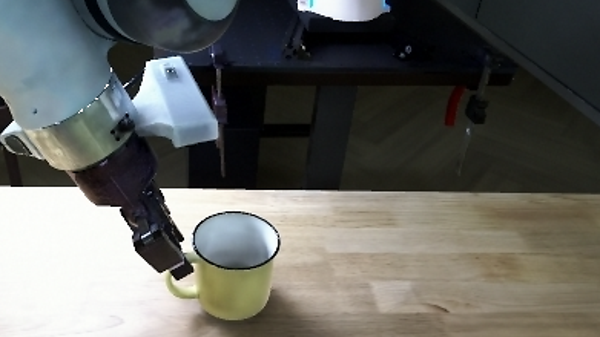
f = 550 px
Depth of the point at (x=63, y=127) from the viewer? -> 401 mm
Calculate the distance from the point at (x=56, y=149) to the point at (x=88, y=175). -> 39 mm
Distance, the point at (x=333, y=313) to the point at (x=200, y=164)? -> 1123 mm
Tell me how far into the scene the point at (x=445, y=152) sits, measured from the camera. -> 2403 mm
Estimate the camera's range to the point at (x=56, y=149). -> 415 mm
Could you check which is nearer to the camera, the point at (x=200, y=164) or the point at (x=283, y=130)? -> the point at (x=200, y=164)
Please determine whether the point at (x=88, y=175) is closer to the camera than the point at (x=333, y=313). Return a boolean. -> true
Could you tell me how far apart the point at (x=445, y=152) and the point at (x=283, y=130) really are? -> 703 mm
